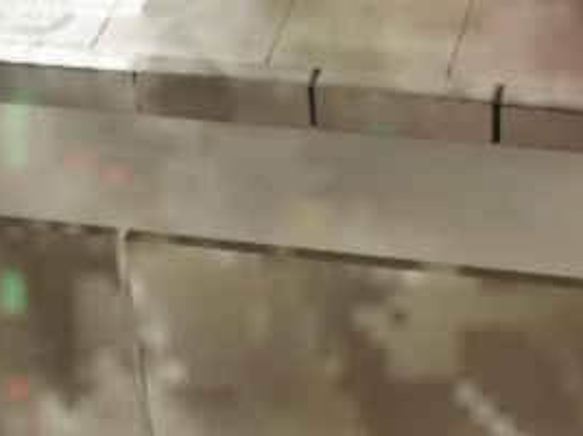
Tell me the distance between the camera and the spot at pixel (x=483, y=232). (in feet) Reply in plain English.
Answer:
Depth: 6.1 feet.
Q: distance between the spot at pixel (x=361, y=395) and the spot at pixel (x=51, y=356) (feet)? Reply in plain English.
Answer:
My estimate is 1.0 feet.
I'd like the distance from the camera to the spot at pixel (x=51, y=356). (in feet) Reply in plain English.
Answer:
6.8 feet.
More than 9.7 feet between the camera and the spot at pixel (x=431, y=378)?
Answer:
No
